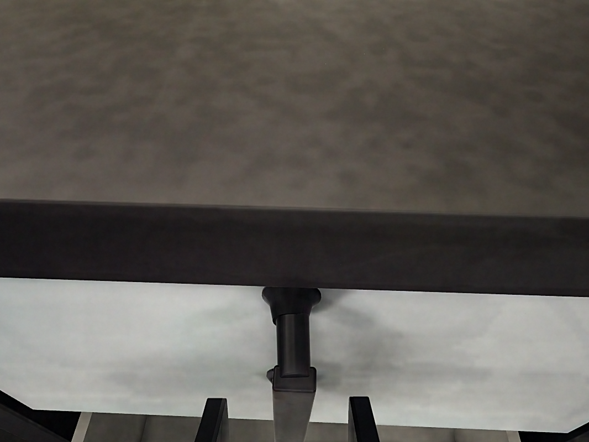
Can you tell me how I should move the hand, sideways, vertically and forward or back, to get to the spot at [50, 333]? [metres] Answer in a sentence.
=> The arm brings its fingertips to the spot at [50, 333] by translating the gripper 0.098 metres left, 0.020 metres up and 0.024 metres forward.
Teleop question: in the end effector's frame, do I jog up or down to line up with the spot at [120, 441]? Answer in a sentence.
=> In the end effector's frame, pointing straight at the spot at [120, 441] requires the gripper to move down.
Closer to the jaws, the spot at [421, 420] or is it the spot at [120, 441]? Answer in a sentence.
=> The jaws are nearer to one of the spot at [421, 420] and the spot at [120, 441], namely the spot at [421, 420].
